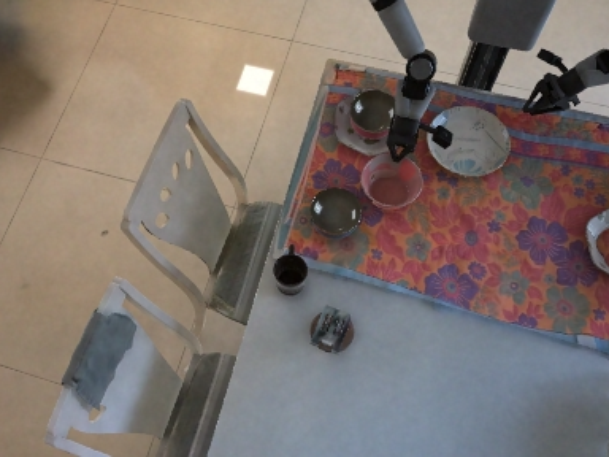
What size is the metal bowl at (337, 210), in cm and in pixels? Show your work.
Real size ~ 12.2 cm
Opposite edges: (317, 194), (353, 230)
Size in pixels = sqrt((353 - 317)**2 + (230 - 194)**2) = 51 px
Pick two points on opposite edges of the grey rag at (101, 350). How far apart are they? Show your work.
Real size ~ 19.4 cm
Opposite edges: (79, 395), (120, 313)
Size in pixels = sqrt((120 - 79)**2 + (395 - 313)**2) = 92 px
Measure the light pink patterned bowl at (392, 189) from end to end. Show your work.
Real size ~ 14.3 cm
Opposite edges: (361, 181), (423, 181)
Size in pixels = 423 - 361 = 62 px
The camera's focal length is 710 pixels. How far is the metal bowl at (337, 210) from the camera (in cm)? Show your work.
Depth = focal length * real size / size in pixels = 710 * 12.2 / 51 = 169.8 cm
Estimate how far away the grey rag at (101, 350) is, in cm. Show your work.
Depth = focal length * real size / size in pixels = 710 * 19.4 / 92 = 149.7 cm
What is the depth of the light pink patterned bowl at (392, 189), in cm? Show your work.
Depth = focal length * real size / size in pixels = 710 * 14.3 / 62 = 163.8 cm
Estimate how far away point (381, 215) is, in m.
1.735
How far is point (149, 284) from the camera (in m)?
2.509
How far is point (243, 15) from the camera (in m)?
2.977
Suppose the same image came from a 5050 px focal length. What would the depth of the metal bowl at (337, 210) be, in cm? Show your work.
Depth = focal length * real size / size in pixels = 5050 * 12.2 / 51 = 1208.0 cm
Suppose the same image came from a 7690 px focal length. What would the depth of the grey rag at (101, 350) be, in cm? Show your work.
Depth = focal length * real size / size in pixels = 7690 * 19.4 / 92 = 1621.6 cm
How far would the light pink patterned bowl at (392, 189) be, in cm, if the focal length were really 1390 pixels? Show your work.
Depth = focal length * real size / size in pixels = 1390 * 14.3 / 62 = 320.6 cm
